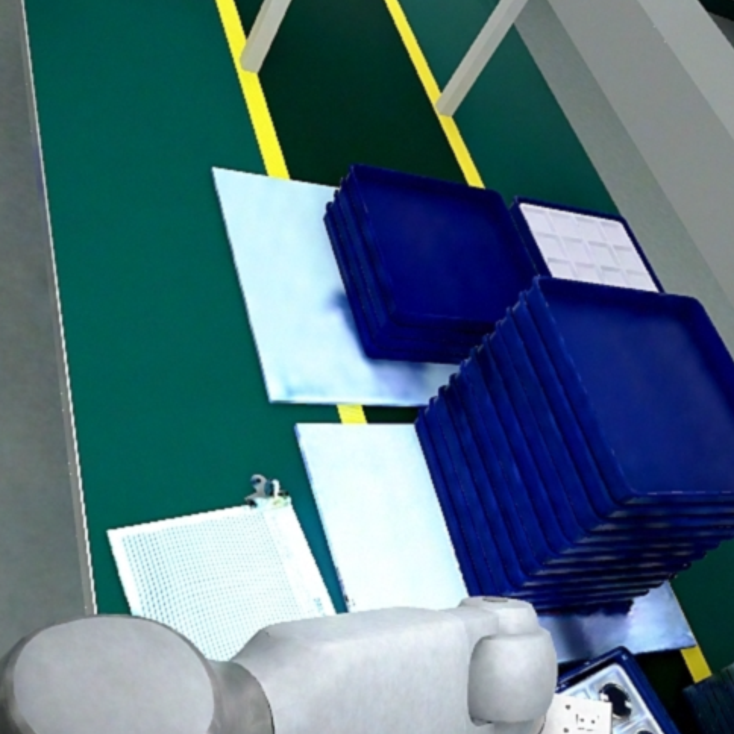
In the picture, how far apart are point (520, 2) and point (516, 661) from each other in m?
1.349

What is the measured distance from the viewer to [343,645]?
533 millimetres

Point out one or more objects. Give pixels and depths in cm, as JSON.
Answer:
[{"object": "dark blue tray", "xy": [634, 436], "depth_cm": 103.8}, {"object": "white board", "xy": [388, 464], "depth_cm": 123.4}, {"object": "clip", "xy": [255, 501], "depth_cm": 110.4}]

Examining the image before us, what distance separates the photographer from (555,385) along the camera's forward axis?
1047mm

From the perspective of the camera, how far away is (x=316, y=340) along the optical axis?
131.2 cm

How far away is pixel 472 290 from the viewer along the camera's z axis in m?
1.398

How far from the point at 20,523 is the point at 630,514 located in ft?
3.989

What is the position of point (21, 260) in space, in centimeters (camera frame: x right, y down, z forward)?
(-78.1, -24.2, 213.7)

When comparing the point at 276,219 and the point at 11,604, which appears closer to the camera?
the point at 276,219

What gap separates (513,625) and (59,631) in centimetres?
35.1

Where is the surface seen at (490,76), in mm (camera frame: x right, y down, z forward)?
(273, -641, 2052)

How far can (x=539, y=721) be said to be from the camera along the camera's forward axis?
0.708 metres

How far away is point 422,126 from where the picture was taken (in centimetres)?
179.6

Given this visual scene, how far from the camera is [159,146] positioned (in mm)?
1420

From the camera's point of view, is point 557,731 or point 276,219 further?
point 276,219

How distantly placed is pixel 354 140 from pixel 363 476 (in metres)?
0.714

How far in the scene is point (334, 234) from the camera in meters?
1.430

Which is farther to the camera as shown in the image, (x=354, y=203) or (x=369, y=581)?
(x=354, y=203)
